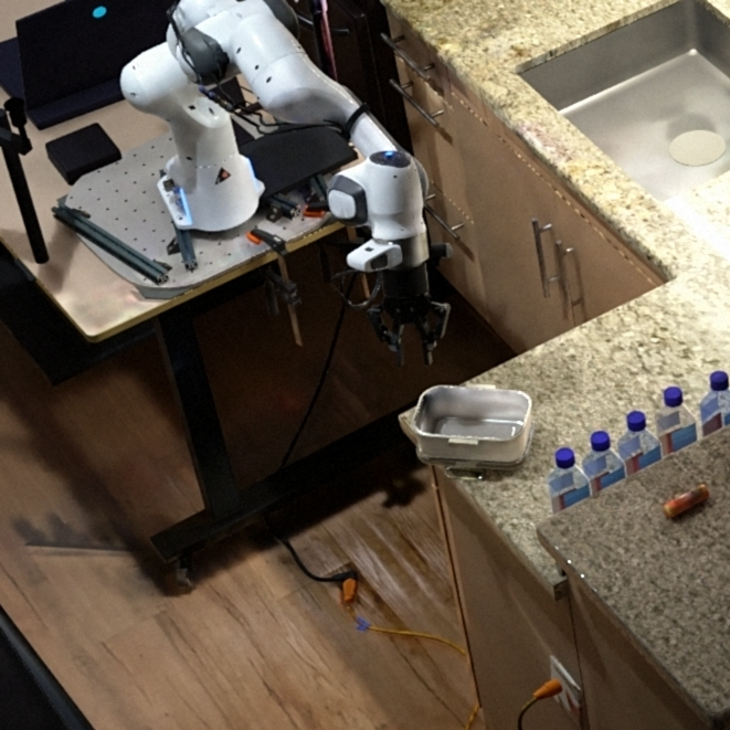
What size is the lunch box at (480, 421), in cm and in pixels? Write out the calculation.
Physical size: about 19.6 cm
Opposite edges: (413, 417), (531, 424)
Apparent size = sqrt((531 - 413)^2 + (424 - 417)^2) = 118 px
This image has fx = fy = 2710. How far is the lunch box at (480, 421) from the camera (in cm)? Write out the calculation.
Distance from the camera = focal length * physical size / apparent size = 2710 * 19.6 / 118 = 450.1 cm
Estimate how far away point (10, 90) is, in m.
5.551
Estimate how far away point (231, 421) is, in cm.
587.9
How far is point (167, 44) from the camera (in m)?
4.896
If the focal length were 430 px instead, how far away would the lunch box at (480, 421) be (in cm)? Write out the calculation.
Distance from the camera = focal length * physical size / apparent size = 430 * 19.6 / 118 = 71.4 cm
